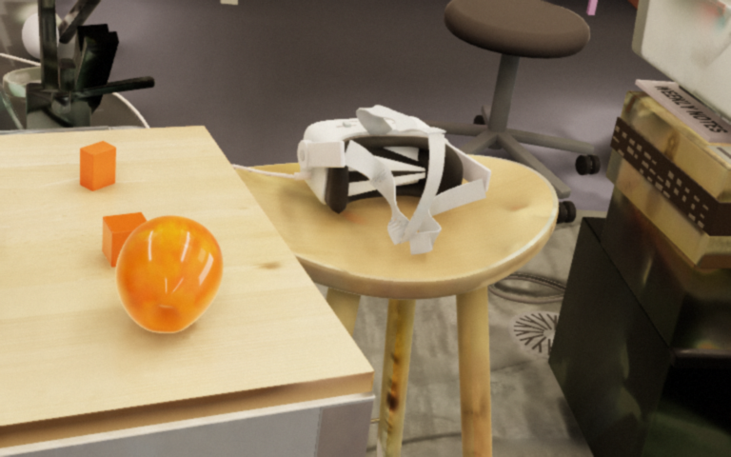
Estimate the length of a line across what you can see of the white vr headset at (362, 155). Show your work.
Physical span: about 19.1 cm
Edge pixels: (309, 126), (454, 207)
Span in pixels = sqrt((454 - 309)^2 + (207 - 126)^2) = 166 px
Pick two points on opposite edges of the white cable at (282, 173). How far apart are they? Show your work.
Physical span: about 8.4 cm
Edge pixels: (240, 170), (311, 176)
Span in pixels = sqrt((311 - 240)^2 + (176 - 170)^2) = 71 px
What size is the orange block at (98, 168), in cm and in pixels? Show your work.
Physical span: about 4.2 cm
Edge pixels: (98, 142), (98, 189)
Span in pixels = 189 - 142 = 47 px
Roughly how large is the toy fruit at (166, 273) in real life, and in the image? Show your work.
Physical span: about 8.4 cm
Edge pixels: (127, 312), (209, 231)
Span in pixels = sqrt((209 - 127)^2 + (312 - 231)^2) = 115 px
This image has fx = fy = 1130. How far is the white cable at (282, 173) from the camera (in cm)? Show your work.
Distance from the camera = focal length * physical span / span in pixels = 1130 * 8.4 / 71 = 133.7 cm
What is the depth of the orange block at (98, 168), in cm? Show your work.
Distance from the camera = focal length * physical span / span in pixels = 1130 * 4.2 / 47 = 101.0 cm
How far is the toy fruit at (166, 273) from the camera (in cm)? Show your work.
Distance from the camera = focal length * physical span / span in pixels = 1130 * 8.4 / 115 = 82.5 cm
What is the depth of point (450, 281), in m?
1.200
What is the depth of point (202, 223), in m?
0.990
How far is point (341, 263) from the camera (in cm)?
117.9
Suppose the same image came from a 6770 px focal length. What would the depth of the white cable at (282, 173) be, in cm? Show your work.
Distance from the camera = focal length * physical span / span in pixels = 6770 * 8.4 / 71 = 801.0 cm
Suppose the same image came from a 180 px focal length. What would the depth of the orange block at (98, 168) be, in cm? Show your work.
Distance from the camera = focal length * physical span / span in pixels = 180 * 4.2 / 47 = 16.1 cm
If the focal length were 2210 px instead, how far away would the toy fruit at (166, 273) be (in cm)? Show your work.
Distance from the camera = focal length * physical span / span in pixels = 2210 * 8.4 / 115 = 161.4 cm
